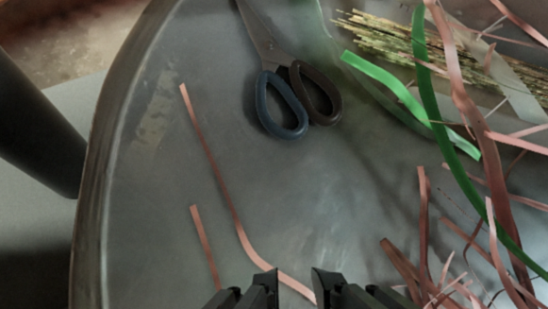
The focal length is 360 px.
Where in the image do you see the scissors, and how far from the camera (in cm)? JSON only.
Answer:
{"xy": [271, 56], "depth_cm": 37.3}

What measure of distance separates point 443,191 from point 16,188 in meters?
0.91

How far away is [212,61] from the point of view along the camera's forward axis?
1.235 feet

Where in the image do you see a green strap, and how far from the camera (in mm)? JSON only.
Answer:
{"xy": [383, 74], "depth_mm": 352}

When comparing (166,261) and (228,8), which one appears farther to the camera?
(228,8)

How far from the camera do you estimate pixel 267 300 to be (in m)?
0.15

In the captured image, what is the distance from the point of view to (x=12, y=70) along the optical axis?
503 millimetres

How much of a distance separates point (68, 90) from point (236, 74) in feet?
2.52

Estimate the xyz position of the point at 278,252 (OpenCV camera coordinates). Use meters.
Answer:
(0.004, 0.085, 0.304)

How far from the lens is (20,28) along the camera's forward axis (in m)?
1.32

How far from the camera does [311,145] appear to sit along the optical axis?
34.8 cm

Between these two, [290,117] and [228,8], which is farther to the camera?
[228,8]

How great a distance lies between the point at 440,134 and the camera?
0.30 metres

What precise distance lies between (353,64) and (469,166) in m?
0.15

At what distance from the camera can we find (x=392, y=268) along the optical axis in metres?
0.31

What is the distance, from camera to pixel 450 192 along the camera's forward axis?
0.34 m

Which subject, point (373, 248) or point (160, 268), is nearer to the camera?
point (160, 268)

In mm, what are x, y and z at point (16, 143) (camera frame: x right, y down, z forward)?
(-418, -19, 560)

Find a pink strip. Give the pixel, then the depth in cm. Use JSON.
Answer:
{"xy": [195, 214], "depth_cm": 30.6}

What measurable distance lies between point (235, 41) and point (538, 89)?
318 mm
